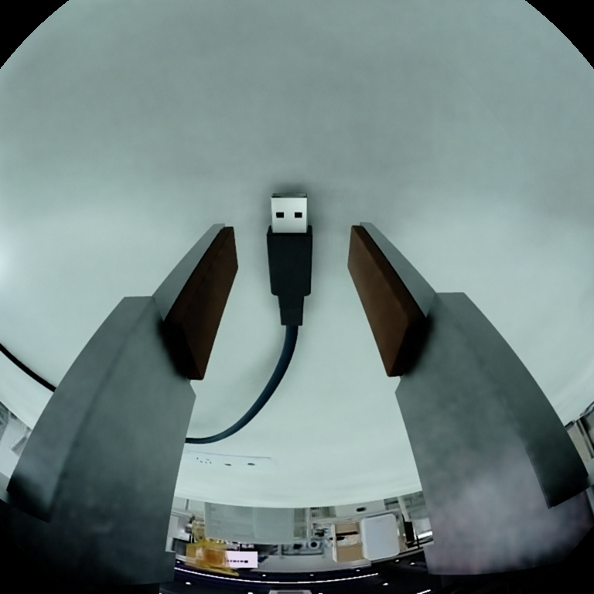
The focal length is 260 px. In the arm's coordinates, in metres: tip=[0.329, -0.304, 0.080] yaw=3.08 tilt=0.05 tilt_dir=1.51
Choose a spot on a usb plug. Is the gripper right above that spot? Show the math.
Usb plug: at (293, 275)
Going straight down, the gripper lands at: (292, 239)
Gap right in the image: about 0.001 m
Gap up in the image: about -0.015 m
Image right, in the arm's axes = (cos(yaw), sin(yaw)) = (cos(3.08), sin(3.08)) = (-0.998, 0.062)
Image up, in the arm's axes = (-sin(yaw), cos(yaw)) = (-0.062, -0.998)
Move = gap right * image right + gap up * image up = 0.001 * (-0.998, 0.062) + (-0.015) * (-0.062, -0.998) = (0.000, 0.015) m
Goal = tip + move = (0.329, -0.304) + (0.000, 0.015) = (0.329, -0.289) m
Distance to move = sqrt(0.000^2 + 0.015^2) = 0.015 m
Lined up (within 0.02 m)? 0.015 < 0.02, so yes
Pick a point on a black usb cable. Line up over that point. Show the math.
Black usb cable: at (285, 358)
Going straight down, the gripper lands at: (292, 239)
Gap right in the image: about -0.004 m
Gap up in the image: about -0.065 m
Image right, in the arm's axes = (cos(yaw), sin(yaw)) = (cos(3.08), sin(3.08)) = (-0.998, 0.062)
Image up, in the arm's axes = (-sin(yaw), cos(yaw)) = (-0.062, -0.998)
Move = gap right * image right + gap up * image up = -0.004 * (-0.998, 0.062) + (-0.065) * (-0.062, -0.998) = (0.008, 0.065) m
Goal = tip + move = (0.329, -0.304) + (0.008, 0.065) = (0.337, -0.239) m
Distance to move = sqrt(0.008^2 + 0.065^2) = 0.065 m
Lined up before moving (within 0.02 m)? 0.065 >= 0.02, so no
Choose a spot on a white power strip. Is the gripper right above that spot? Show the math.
White power strip: at (204, 457)
Going straight down, the gripper lands at: (292, 239)
Gap right in the image: about -0.108 m
Gap up in the image: about -0.272 m
Image right, in the arm's axes = (cos(yaw), sin(yaw)) = (cos(3.08), sin(3.08)) = (-0.998, 0.062)
Image up, in the arm's axes = (-sin(yaw), cos(yaw)) = (-0.062, -0.998)
Move = gap right * image right + gap up * image up = -0.108 * (-0.998, 0.062) + (-0.272) * (-0.062, -0.998) = (0.125, 0.265) m
Goal = tip + move = (0.329, -0.304) + (0.125, 0.265) = (0.454, -0.039) m
Distance to move = sqrt(0.125^2 + 0.265^2) = 0.293 m
Lined up (within 0.02 m)? 0.293 >= 0.02, so no
